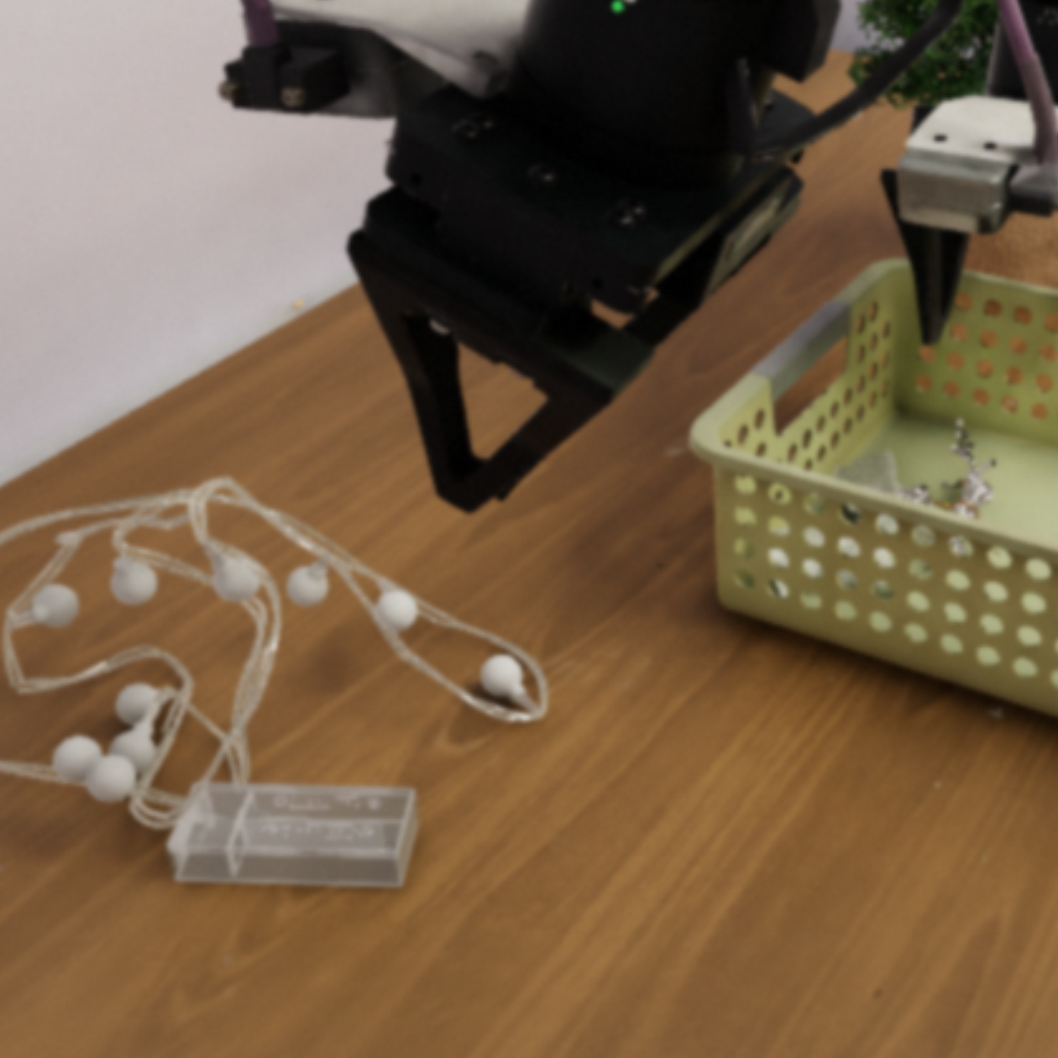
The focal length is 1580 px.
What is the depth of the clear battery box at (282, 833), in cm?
51.8
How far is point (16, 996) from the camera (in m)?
0.489
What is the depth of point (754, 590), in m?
0.644
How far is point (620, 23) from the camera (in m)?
0.320
